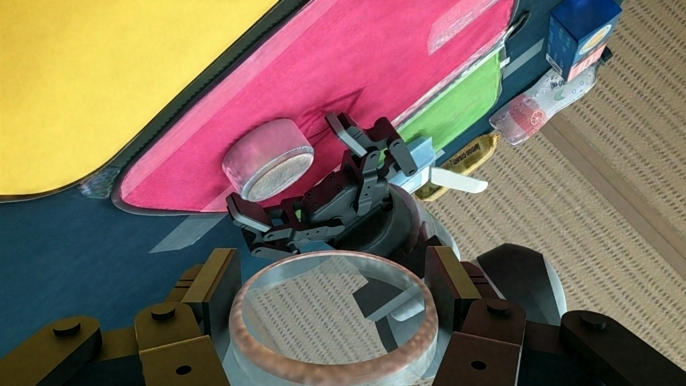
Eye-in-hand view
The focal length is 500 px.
- Which is nearer to the camera, would you say: the spot at pixel column 16, row 15 or the yellow snack package at column 463, row 165?
= spot at pixel column 16, row 15
- Which is nearer to the camera, would you say: the small round container at column 261, row 169 or the green cloth at column 460, row 111?
= small round container
- Which is nearer to the camera, would you say: the spot at pixel column 638, row 20 or the spot at pixel column 389, row 105?
= spot at pixel column 389, row 105
- Which is nearer to the camera, would you say: the spot at pixel column 494, row 151 or the spot at pixel column 355, row 139?
= spot at pixel column 355, row 139
